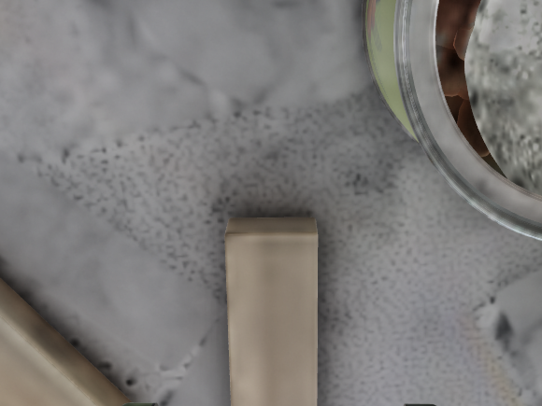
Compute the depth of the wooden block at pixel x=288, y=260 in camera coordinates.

~19.4 cm

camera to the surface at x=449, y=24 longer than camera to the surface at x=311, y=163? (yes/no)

No

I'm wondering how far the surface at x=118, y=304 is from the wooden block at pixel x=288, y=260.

~5.6 cm

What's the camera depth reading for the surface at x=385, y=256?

~21.0 cm

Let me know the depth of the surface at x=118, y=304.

~21.5 cm

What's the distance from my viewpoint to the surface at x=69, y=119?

~20.0 cm

